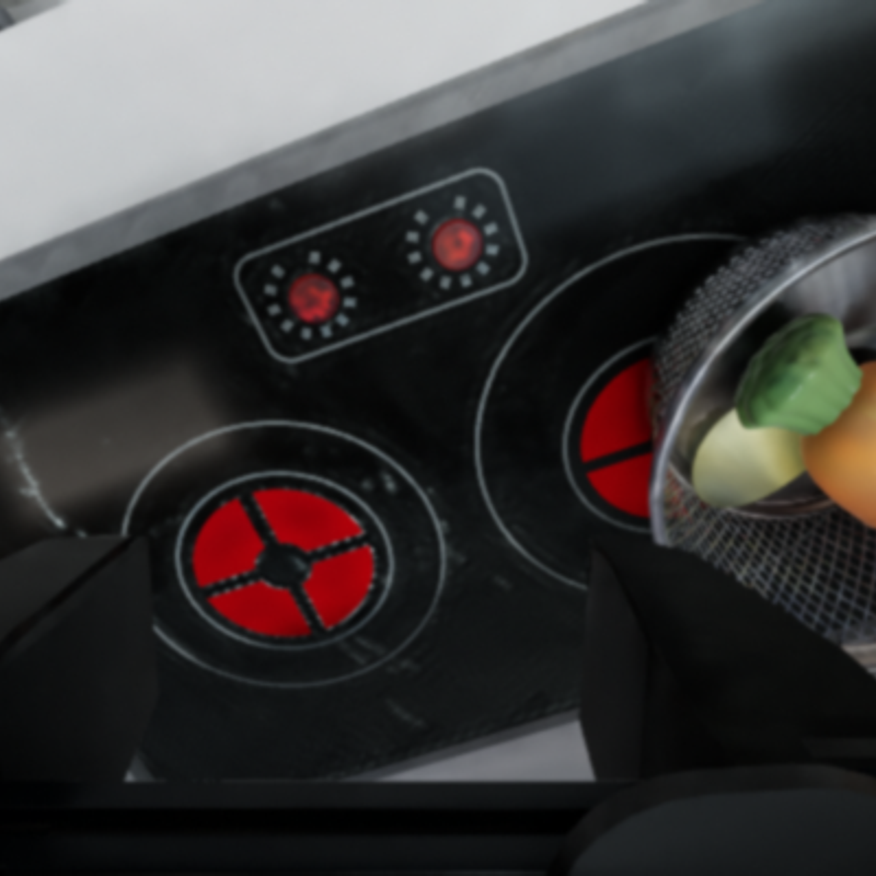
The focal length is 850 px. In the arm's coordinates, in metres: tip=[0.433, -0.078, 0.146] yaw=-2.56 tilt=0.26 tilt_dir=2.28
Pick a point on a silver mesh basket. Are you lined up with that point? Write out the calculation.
Silver mesh basket: at (699, 364)
Going straight down, the gripper lands at: (373, 316)
Gap right in the picture ≈ 0.063 m
Gap up in the picture ≈ 0.008 m, ignoring height (the point only appears below the landing spot because of the viewpoint)
Picture right, in the arm's axes = (cos(yaw), sin(yaw)) = (cos(-2.56), sin(-2.56)) = (-0.836, -0.549)
Picture up, in the arm's axes = (-sin(yaw), cos(yaw)) = (0.549, -0.836)
Move = gap right · picture right + gap up · picture up = 0.063 · (-0.836, -0.549) + 0.008 · (0.549, -0.836) = (-0.048, -0.041) m
Goal = tip + move = (0.433, -0.078) + (-0.048, -0.041) = (0.385, -0.119) m
Distance to move = √((-0.048)² + (-0.041)²) = 0.063 m
Lined up (within 0.02 m)? 0.063 ≥ 0.02, so no
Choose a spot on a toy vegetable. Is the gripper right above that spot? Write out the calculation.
Toy vegetable: at (850, 412)
Going straight down, the gripper lands at: (373, 316)
Gap right in the picture ≈ 0.107 m
Gap up in the picture ≈ -0.013 m
Picture right, in the arm's axes = (cos(yaw), sin(yaw)) = (cos(-2.56), sin(-2.56)) = (-0.836, -0.549)
Picture up, in the arm's axes = (-sin(yaw), cos(yaw)) = (0.549, -0.836)
Move = gap right · picture right + gap up · picture up = 0.107 · (-0.836, -0.549) + (-0.013) · (0.549, -0.836) = (-0.097, -0.048) m
Goal = tip + move = (0.433, -0.078) + (-0.097, -0.048) = (0.336, -0.126) m
Distance to move = √((-0.097)² + (-0.048)²) = 0.108 m
Lined up (within 0.02 m)? 0.108 ≥ 0.02, so no
